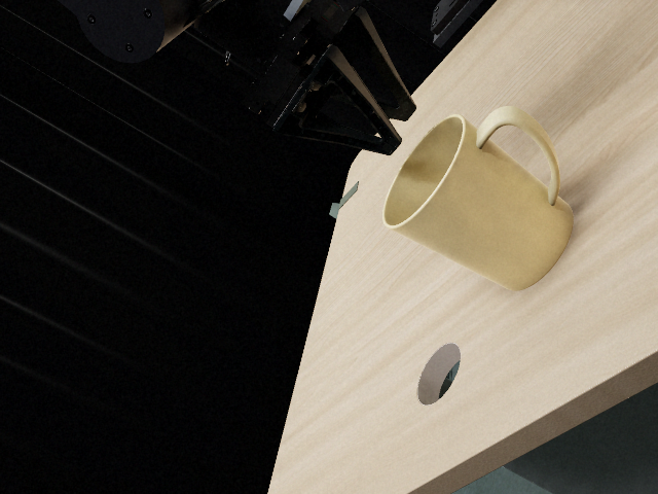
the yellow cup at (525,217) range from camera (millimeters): 493
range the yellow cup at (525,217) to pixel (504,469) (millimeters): 1160
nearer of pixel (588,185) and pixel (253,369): pixel (588,185)
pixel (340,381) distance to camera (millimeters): 719
